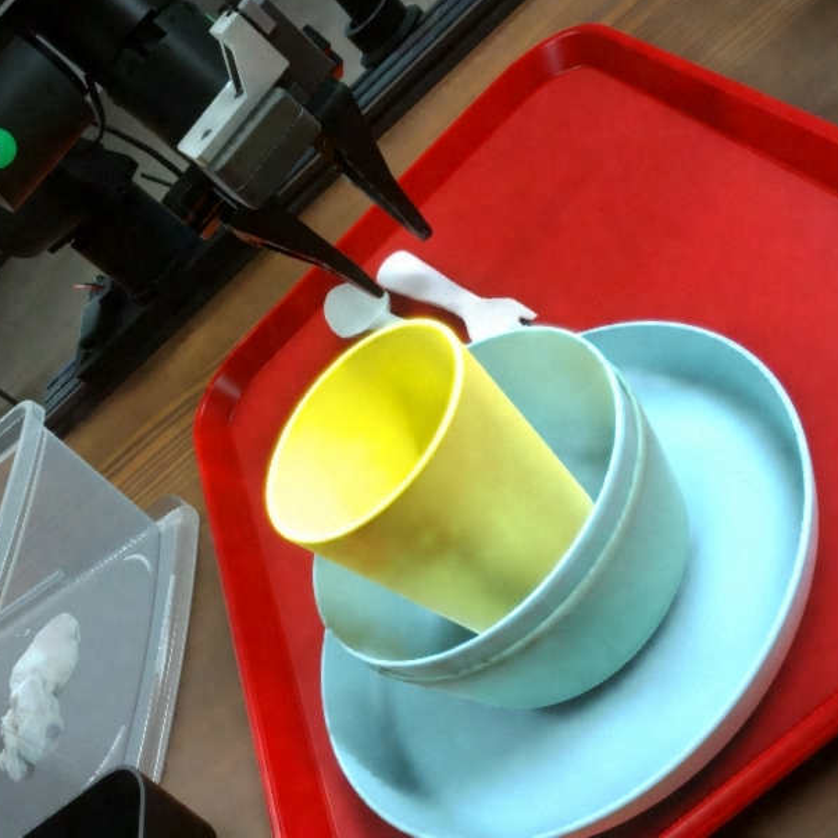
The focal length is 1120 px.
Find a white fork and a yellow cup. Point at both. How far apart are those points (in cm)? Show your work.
White fork: pixel (435, 291), depth: about 53.2 cm
Yellow cup: pixel (441, 446), depth: about 29.4 cm
Gap across the image: about 6.7 cm
Depth gap = 53.2 - 29.4 = 23.8 cm
Total distance = sqrt(gap across the image^2 + depth gap^2) = sqrt(6.7^2 + 23.8^2) = 24.7 cm
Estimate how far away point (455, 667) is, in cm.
31.0
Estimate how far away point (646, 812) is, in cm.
30.4
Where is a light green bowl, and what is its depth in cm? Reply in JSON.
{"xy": [606, 635], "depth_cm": 31.2}
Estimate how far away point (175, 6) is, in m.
0.498
